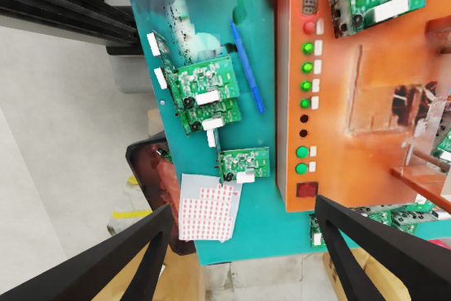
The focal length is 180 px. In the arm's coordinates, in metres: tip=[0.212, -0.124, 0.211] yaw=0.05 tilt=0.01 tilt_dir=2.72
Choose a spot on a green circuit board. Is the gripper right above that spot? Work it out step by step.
Green circuit board: at (253, 160)
Spot straight below the gripper: (241, 122)
Error right in the image ~ 0.018 m
Error up in the image ~ -0.065 m
Image right, in the arm's axes = (cos(yaw), sin(yaw)) = (cos(0.05), sin(0.05)) = (0.999, 0.050)
Image up, in the arm's axes = (-sin(yaw), cos(yaw)) = (-0.050, 0.999)
Move = error right * image right + error up * image up = 0.018 * (0.999, 0.050) + (-0.065) * (-0.050, 0.999) = (0.021, -0.064) m
New position = tip + move = (0.212, -0.124) + (0.021, -0.064) = (0.233, -0.188) m
Distance to move = sqrt(0.021**2 + (-0.064)**2) = 0.067 m
Lined up (within 0.02 m)? 0.067 >= 0.02, so no
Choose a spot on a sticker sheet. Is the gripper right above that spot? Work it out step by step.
Sticker sheet: at (208, 211)
Spot straight below the gripper: (241, 122)
Error right in the image ~ -0.074 m
Error up in the image ~ -0.177 m
Image right, in the arm's axes = (cos(yaw), sin(yaw)) = (cos(0.05), sin(0.05)) = (0.999, 0.050)
Image up, in the arm's axes = (-sin(yaw), cos(yaw)) = (-0.050, 0.999)
Move = error right * image right + error up * image up = -0.074 * (0.999, 0.050) + (-0.177) * (-0.050, 0.999) = (-0.065, -0.181) m
New position = tip + move = (0.212, -0.124) + (-0.065, -0.181) = (0.147, -0.305) m
Distance to move = sqrt((-0.065)**2 + (-0.181)**2) = 0.192 m
Lined up (within 0.02 m)? 0.192 >= 0.02, so no
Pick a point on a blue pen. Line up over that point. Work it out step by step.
Blue pen: at (238, 40)
Spot straight below the gripper: (241, 122)
Error right in the image ~ 0.002 m
Error up in the image ~ 0.119 m
Image right, in the arm's axes = (cos(yaw), sin(yaw)) = (cos(0.05), sin(0.05)) = (0.999, 0.050)
Image up, in the arm's axes = (-sin(yaw), cos(yaw)) = (-0.050, 0.999)
Move = error right * image right + error up * image up = 0.002 * (0.999, 0.050) + 0.119 * (-0.050, 0.999) = (-0.004, 0.119) m
New position = tip + move = (0.212, -0.124) + (-0.004, 0.119) = (0.208, -0.005) m
Distance to move = sqrt((-0.004)**2 + 0.119**2) = 0.119 m
Lined up to begin with (within 0.02 m)? 0.119 >= 0.02, so no
